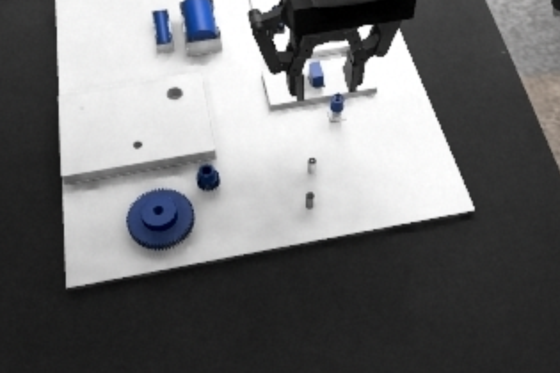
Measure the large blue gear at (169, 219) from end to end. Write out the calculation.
Actual span ~ 6.3 cm
Edges: (126, 219), (195, 219)
Span in pixels = 195 - 126 = 69 px
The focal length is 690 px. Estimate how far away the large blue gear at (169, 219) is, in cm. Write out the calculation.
Depth = focal length * actual span / span in pixels = 690 * 6.3 / 69 = 63.0 cm
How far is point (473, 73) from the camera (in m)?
0.76
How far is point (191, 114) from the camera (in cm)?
70.4
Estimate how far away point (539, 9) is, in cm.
192.3
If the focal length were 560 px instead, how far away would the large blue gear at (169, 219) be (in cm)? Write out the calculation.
Depth = focal length * actual span / span in pixels = 560 * 6.3 / 69 = 51.1 cm
